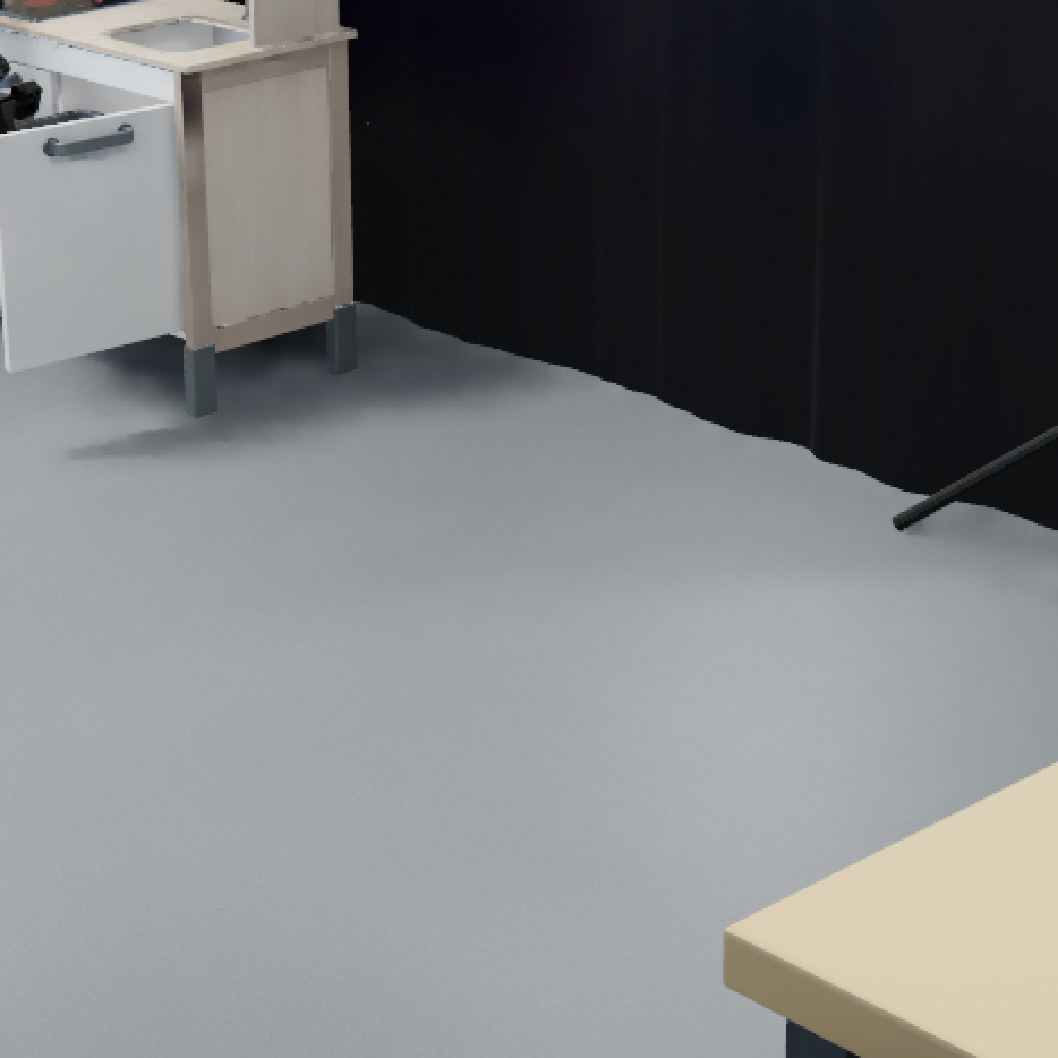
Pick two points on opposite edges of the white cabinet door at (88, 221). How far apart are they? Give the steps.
Physical size ≈ 35.7 cm
Endpoints: (81, 120), (98, 351)
Size in pixels = √((98 − 81)² + (351 − 120)²) = 232 px
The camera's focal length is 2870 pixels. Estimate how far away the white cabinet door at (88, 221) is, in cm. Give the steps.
Depth = focal length × physical size / size in pixels = 2870 × 35.7 / 232 = 441.6 cm
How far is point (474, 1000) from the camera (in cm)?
282.6
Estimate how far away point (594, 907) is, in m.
2.991
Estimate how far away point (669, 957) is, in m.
2.892
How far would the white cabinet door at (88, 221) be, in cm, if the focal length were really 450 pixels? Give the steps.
Depth = focal length × physical size / size in pixels = 450 × 35.7 / 232 = 69.2 cm
